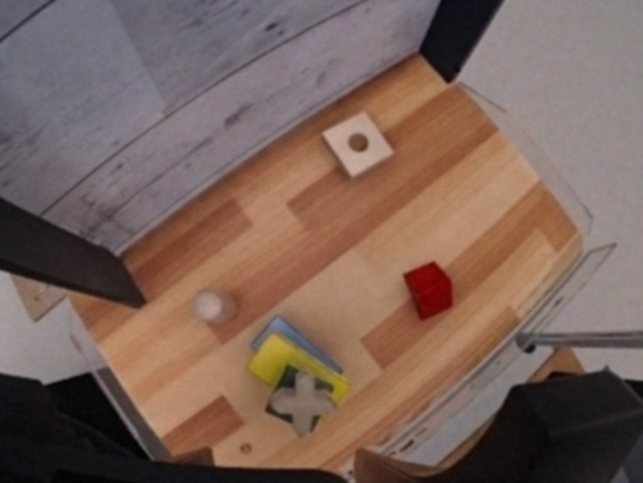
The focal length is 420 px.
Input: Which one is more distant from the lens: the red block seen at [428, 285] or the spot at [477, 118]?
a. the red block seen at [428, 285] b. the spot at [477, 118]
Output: b
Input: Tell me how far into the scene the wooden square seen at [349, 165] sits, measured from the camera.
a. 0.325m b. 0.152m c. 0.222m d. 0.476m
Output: a
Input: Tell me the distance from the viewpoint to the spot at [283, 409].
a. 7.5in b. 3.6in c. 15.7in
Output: a
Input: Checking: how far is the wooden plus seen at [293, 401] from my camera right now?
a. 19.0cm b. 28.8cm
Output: a
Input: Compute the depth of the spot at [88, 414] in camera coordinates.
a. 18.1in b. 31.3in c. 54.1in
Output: a
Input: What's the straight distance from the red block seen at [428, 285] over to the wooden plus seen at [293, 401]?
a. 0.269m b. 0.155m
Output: b
